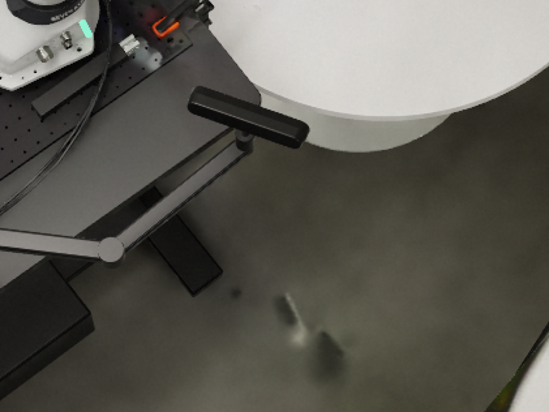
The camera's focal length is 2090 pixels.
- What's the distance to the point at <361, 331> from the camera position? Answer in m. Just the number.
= 4.26
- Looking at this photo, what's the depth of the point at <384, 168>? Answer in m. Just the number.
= 4.37
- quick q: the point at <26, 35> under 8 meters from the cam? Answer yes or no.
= Yes.
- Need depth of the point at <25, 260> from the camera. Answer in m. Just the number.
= 3.26
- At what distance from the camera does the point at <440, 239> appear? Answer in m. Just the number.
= 4.33
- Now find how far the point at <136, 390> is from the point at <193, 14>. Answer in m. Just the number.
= 1.09
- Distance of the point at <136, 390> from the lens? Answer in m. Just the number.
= 4.22
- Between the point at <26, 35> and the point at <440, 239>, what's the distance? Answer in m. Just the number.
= 1.36
